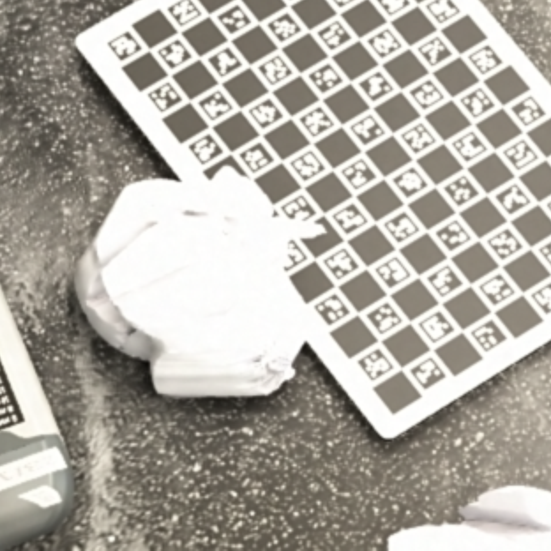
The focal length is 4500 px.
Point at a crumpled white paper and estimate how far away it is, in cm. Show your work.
Position in the image: (221, 304)
Endpoints: (104, 222), (300, 348)
Apparent size = sqrt((300 - 104)^2 + (348 - 222)^2) = 233 px
Real size: about 12.4 cm
Depth = focal length * real size / apparent size = 4500 * 12.4 / 233 = 239.5 cm
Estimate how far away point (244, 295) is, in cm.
234.6
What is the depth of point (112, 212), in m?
2.40
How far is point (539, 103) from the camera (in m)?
2.48
